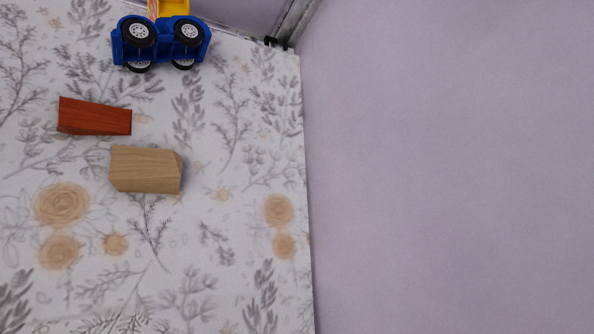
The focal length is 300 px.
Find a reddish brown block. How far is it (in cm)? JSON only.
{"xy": [83, 111], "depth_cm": 28.2}
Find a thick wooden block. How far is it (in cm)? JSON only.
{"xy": [158, 175], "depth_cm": 28.1}
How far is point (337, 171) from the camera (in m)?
0.328
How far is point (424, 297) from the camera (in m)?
0.211
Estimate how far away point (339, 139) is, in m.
0.332
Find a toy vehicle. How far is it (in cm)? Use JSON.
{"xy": [185, 33], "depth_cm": 31.4}
